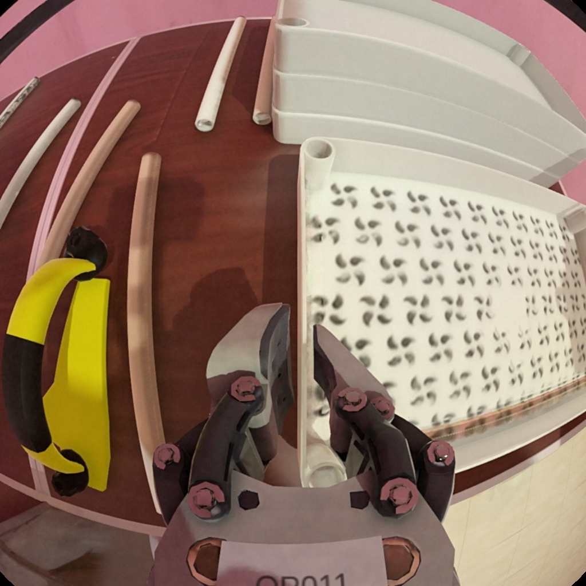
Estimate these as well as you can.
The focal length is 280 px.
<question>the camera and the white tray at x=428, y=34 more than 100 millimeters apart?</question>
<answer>Yes.</answer>
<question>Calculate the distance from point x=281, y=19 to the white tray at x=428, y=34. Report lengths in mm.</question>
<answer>185 millimeters.</answer>
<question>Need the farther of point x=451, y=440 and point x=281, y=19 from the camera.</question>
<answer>Point x=451, y=440.</answer>
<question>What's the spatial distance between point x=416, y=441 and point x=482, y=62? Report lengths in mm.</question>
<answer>329 millimeters.</answer>
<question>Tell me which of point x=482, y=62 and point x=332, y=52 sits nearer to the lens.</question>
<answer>Point x=332, y=52.</answer>
